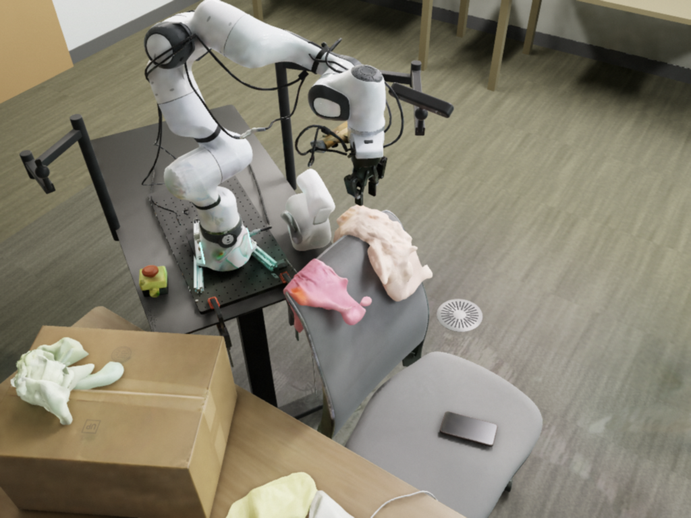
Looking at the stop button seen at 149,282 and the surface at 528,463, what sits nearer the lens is the stop button seen at 149,282.
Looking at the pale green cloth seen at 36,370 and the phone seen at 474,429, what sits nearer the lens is the pale green cloth.
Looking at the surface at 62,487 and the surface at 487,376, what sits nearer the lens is the surface at 62,487.
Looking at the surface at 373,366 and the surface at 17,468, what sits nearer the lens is the surface at 17,468.
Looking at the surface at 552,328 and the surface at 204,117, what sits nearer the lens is the surface at 204,117.
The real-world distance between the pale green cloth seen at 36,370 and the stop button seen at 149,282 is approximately 0.49 m.
